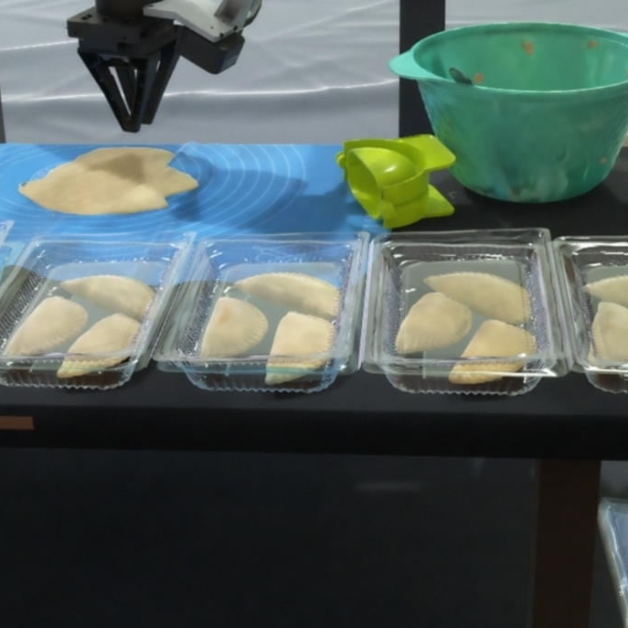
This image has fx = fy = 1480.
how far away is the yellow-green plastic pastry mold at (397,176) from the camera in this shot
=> 1092 mm.
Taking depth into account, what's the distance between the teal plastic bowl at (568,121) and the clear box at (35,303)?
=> 401 mm.
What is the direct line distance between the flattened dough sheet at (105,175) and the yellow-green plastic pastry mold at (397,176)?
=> 257 mm.
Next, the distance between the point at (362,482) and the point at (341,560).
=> 105 mm.
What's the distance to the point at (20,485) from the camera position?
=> 1217 mm.
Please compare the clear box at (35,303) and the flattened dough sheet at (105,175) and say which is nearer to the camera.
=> The clear box.
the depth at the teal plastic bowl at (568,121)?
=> 1063 mm.
